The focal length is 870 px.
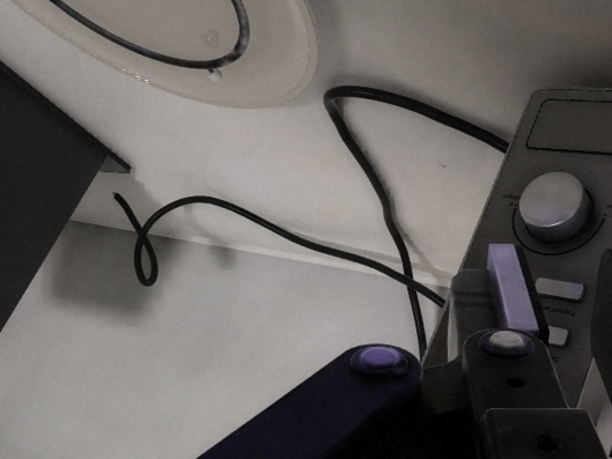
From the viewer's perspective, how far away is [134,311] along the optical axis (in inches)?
40.12

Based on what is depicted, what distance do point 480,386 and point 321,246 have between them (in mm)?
710

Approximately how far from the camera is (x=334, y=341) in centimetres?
83.5

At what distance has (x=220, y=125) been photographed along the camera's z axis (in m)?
0.702

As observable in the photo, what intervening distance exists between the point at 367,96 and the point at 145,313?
0.555 metres

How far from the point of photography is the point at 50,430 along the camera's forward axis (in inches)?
38.96

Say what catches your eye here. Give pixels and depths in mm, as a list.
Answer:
- power cord (419,105): 527 mm

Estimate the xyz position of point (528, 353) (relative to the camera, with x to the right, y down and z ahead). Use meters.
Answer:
(0.031, 0.017, 0.117)

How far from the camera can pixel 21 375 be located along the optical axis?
107.0 cm

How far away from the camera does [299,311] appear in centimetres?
88.1

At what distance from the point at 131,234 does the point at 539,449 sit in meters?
1.039

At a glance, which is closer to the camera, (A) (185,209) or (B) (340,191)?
(B) (340,191)

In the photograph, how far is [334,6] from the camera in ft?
1.588

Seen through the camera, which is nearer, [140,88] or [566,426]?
[566,426]

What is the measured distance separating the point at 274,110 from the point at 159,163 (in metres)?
0.245

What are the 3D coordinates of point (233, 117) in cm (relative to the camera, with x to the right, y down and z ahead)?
(-5.5, -8.6, 67.8)

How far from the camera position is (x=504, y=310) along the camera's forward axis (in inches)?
5.30

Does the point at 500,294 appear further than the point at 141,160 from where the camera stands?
No
